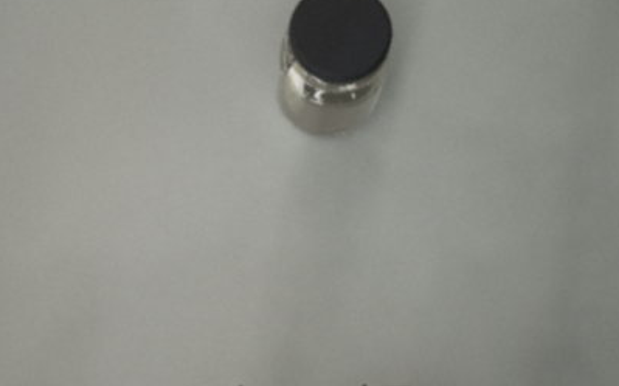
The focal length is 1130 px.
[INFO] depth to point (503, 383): 22.7 centimeters.
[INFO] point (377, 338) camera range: 22.8 centimeters.
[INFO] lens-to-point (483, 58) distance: 24.4 centimeters.
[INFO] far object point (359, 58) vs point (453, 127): Point (453, 127).
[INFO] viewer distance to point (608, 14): 24.9 centimeters.
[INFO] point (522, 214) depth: 23.6 centimeters.
